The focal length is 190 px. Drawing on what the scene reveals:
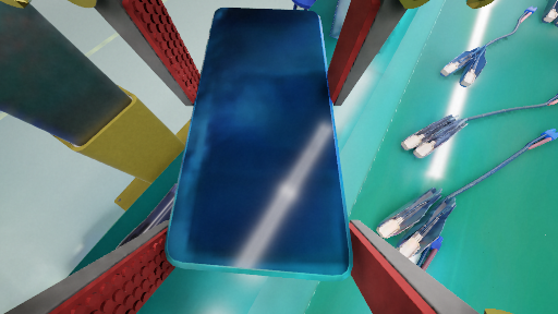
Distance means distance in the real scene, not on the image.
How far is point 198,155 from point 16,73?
1.100 ft

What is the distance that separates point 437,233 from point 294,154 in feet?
1.022

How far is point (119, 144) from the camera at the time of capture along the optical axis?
38.7 cm

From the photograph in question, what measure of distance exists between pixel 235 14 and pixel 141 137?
1.305 feet

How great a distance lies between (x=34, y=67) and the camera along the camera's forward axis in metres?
0.248

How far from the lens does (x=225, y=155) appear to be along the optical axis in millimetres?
97

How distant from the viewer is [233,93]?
0.369ft

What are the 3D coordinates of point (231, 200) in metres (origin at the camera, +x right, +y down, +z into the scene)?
(-0.022, 0.020, 0.088)

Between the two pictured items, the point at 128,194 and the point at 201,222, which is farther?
the point at 128,194

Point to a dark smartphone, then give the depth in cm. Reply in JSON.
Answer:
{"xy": [294, 209], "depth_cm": 8.7}

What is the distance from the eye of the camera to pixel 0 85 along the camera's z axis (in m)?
0.232

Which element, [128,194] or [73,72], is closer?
[73,72]

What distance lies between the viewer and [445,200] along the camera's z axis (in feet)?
1.020

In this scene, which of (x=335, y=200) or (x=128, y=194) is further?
(x=128, y=194)

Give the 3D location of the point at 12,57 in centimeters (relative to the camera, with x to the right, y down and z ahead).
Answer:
(-32.0, -12.0, 22.9)

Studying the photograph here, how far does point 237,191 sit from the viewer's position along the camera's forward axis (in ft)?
0.295

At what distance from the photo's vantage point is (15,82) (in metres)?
0.241

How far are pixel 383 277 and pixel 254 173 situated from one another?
0.063 meters

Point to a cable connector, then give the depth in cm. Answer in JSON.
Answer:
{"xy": [415, 209], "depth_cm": 31.6}
